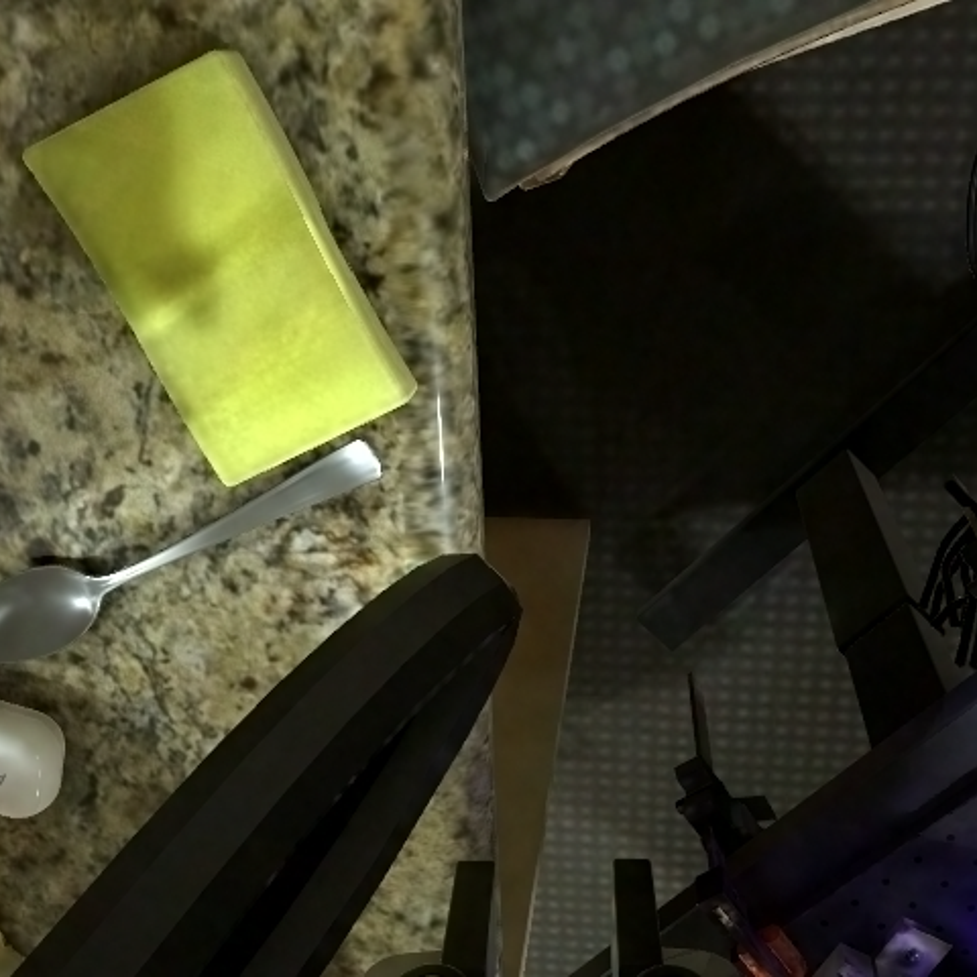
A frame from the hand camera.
side-to-side offset of the metal spoon at x=31, y=615 from fingertips
Give it in mm. Use a full sentence.
The TCP must translate sideways to align with the metal spoon at x=31, y=615, by 193 mm left.
would 400 mm of forward travel leave the gripper short of the metal spoon at x=31, y=615
no
remaining fingertip advance to the yellow sponge at x=237, y=204 in mm? Use a full sentence.
The approach depth from the fingertips to the yellow sponge at x=237, y=204 is about 146 mm.
how do i move the hand so it points straight at pixel x=208, y=231, left/right and up/down
Give it in mm. Use a full sentence.
The lateral and vertical move bringing the gripper in line with pixel x=208, y=231 is 104 mm left and 136 mm up.
how about the yellow sponge at x=237, y=204, up or down from the tool axis in the gripper cam? Use a full sentence.
In image space, the end effector points at the yellow sponge at x=237, y=204 after moving up.
Does the yellow sponge at x=237, y=204 lie left or right of the jaws? Use a full sentence.
Compared with the jaws, the yellow sponge at x=237, y=204 is off to the left.
Give me the side offset to pixel x=112, y=642, measured from the fingertips. Give it in mm. Use a full sentence.
The lateral move that lines the hand up with pixel x=112, y=642 is 165 mm left.
